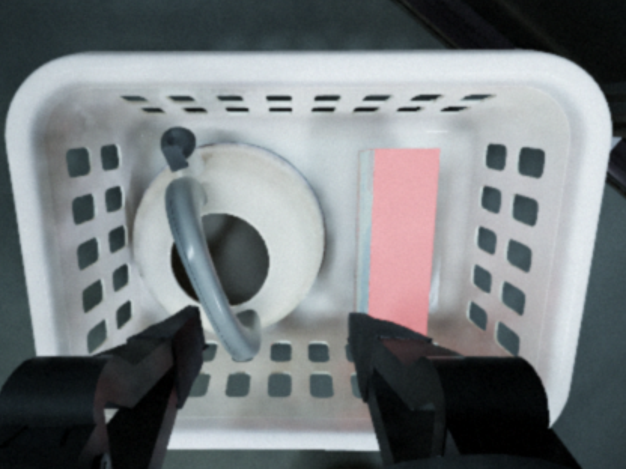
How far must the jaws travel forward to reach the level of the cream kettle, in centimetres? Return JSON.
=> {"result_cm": 18}
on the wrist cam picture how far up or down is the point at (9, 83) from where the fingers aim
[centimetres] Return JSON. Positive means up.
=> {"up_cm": 9}
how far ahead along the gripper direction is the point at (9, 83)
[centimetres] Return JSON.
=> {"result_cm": 19}
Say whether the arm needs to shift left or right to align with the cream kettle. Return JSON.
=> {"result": "left"}
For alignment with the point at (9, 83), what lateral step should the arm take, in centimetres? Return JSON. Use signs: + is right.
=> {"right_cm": -17}
